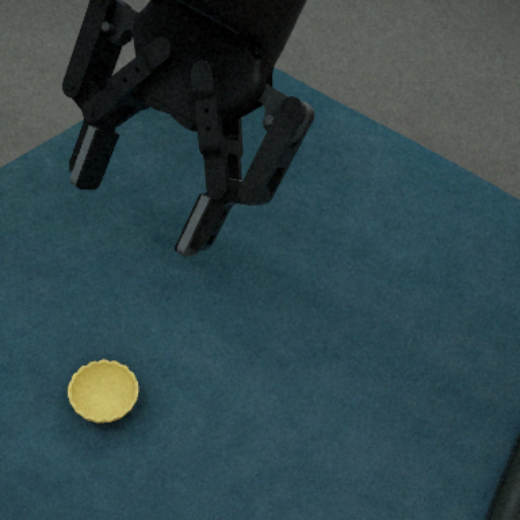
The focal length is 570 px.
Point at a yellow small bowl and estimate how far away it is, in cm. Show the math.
Pixel: (94, 385)
Opposite edges: (68, 391), (138, 391)
Span in the image = 138 - 68 = 70 px
Actual span ≈ 4.8 cm
Depth = focal length · actual span / span in the image = 570 · 4.8 / 70 = 39.1 cm
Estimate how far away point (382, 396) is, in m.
0.469
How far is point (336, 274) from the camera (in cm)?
53.4
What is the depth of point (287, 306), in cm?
50.0
